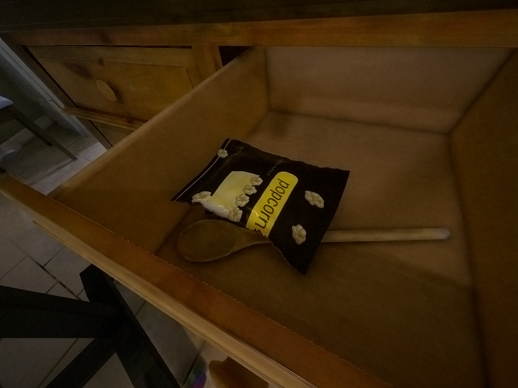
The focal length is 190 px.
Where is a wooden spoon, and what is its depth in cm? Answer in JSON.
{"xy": [204, 239], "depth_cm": 23.3}
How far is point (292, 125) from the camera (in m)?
0.38
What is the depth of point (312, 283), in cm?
19.7
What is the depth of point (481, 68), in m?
0.25
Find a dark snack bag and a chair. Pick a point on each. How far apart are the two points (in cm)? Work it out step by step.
Dark snack bag: at (300, 225), depth ≈ 19.2 cm
Chair: at (5, 110), depth ≈ 113.7 cm
Difference in the image plane ≈ 165.5 cm
Depth difference = 113.7 − 19.2 = 94.5 cm
Straight-line distance = √(difference in the image plane² + depth difference²) = √(165.5² + 94.5²) = 190.6 cm
